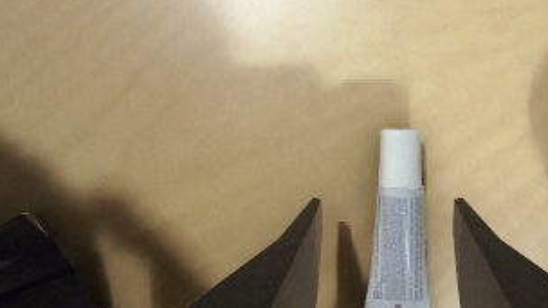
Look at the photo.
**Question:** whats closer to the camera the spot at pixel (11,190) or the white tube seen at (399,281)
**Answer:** the white tube seen at (399,281)

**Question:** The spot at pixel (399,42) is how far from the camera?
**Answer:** 15.5 cm

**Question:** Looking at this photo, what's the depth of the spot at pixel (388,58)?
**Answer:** 15.6 cm

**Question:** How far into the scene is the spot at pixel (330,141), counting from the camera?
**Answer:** 16.1 cm

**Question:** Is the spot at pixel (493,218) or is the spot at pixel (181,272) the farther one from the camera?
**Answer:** the spot at pixel (181,272)

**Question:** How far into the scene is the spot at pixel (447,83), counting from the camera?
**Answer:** 15.2 cm

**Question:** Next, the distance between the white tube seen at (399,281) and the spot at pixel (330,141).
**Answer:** 5.5 cm

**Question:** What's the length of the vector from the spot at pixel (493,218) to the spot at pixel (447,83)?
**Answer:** 5.3 cm

